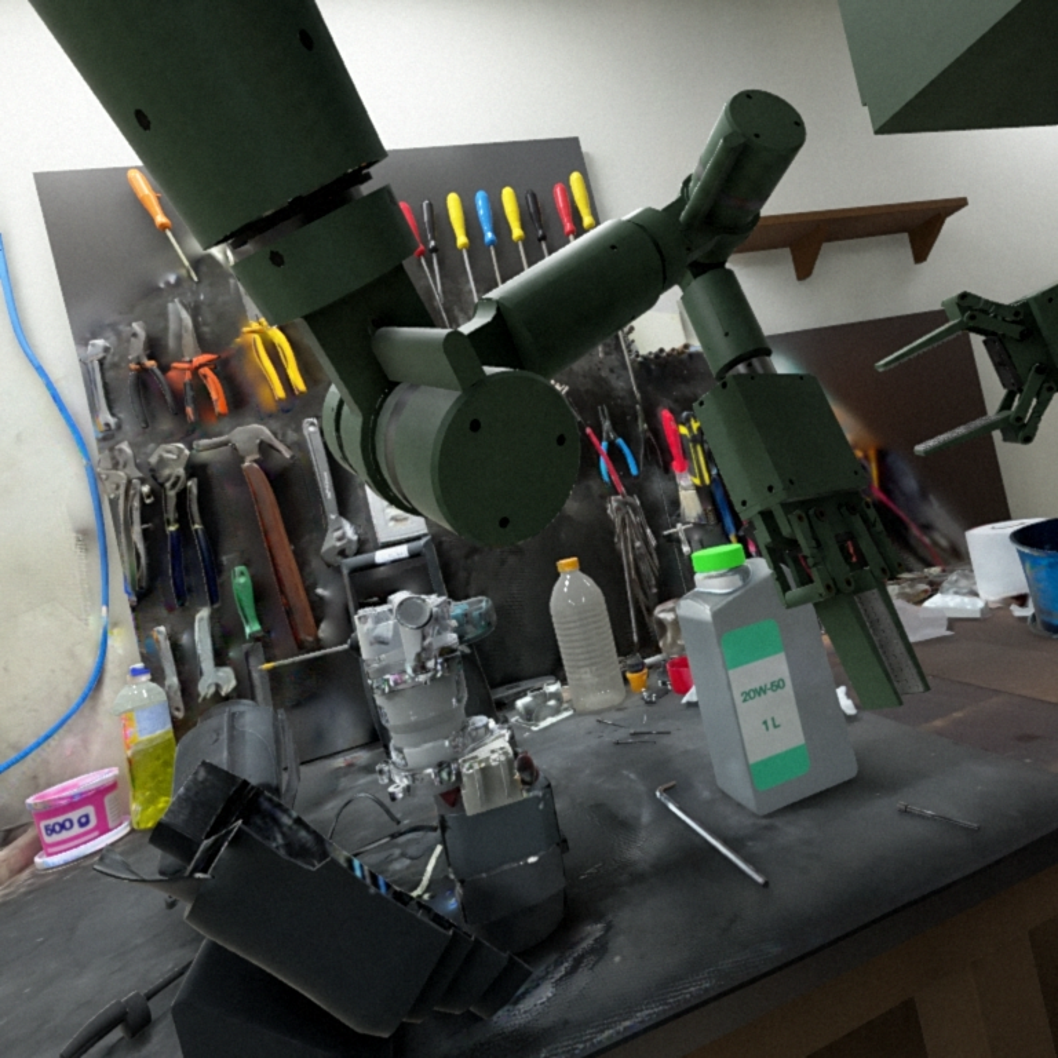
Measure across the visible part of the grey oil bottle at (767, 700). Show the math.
True size ≈ 19.9 cm
Opposite edges: (732, 567), (794, 801)
Size in the image = √((794 − 732)² + (801 − 567)²) = 242 px
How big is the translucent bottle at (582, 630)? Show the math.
True size ≈ 19.9 cm
Opposite edges: (569, 570), (601, 710)
Size in the image = √((601 − 569)² + (710 − 570)²) = 144 px
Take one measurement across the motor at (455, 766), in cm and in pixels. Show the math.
True size ≈ 20.4 cm
Opposite edges: (402, 672), (550, 933)
Size in the image = √((550 − 402)² + (933 − 672)²) = 300 px
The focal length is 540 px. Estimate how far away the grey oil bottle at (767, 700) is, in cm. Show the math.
Depth = focal length × true size / size in the image = 540 × 19.9 / 242 = 44.4 cm
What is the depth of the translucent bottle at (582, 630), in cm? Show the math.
Depth = focal length × true size / size in the image = 540 × 19.9 / 144 = 74.6 cm
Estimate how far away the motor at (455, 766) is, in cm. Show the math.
Depth = focal length × true size / size in the image = 540 × 20.4 / 300 = 36.7 cm
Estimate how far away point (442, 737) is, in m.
0.366
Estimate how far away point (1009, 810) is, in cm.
38.5
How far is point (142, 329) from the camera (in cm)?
80.4
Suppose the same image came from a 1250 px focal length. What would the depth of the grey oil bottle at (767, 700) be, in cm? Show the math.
Depth = focal length × true size / size in the image = 1250 × 19.9 / 242 = 102.8 cm
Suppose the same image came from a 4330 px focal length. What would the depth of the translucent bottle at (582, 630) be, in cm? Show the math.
Depth = focal length × true size / size in the image = 4330 × 19.9 / 144 = 598.4 cm
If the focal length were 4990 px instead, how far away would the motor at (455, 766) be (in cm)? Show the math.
Depth = focal length × true size / size in the image = 4990 × 20.4 / 300 = 339.3 cm
